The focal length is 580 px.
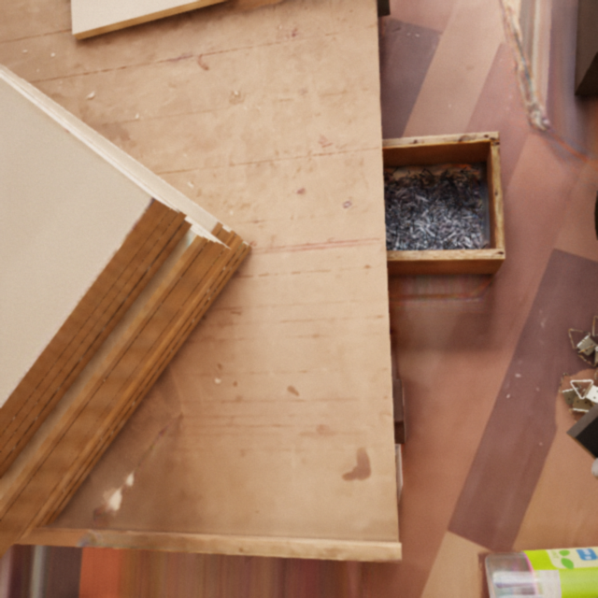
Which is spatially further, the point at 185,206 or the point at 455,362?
the point at 455,362

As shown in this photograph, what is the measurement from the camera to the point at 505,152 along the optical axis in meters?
0.618

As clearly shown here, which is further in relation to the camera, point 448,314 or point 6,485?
point 448,314

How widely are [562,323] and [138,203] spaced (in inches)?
17.68

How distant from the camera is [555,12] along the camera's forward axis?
2.045 feet

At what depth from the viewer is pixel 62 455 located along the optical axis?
1.348 ft

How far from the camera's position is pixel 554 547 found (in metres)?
0.563

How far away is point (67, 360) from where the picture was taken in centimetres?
35.1

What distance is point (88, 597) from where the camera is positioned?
0.656 m

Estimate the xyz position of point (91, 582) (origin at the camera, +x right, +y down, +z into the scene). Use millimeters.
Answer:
(-235, 320, 658)

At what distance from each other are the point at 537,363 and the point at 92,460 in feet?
1.446

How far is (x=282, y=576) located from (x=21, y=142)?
1.620 feet

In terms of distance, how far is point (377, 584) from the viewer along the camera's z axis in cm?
59.3

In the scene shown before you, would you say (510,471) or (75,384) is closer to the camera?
(75,384)

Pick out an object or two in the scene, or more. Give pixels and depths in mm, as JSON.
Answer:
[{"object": "stacked board", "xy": [19, 447], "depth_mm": 368}]

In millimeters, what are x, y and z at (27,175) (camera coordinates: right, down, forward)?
(-157, -72, 336)

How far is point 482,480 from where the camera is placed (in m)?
0.584

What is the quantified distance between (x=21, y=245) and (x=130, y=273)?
0.061m
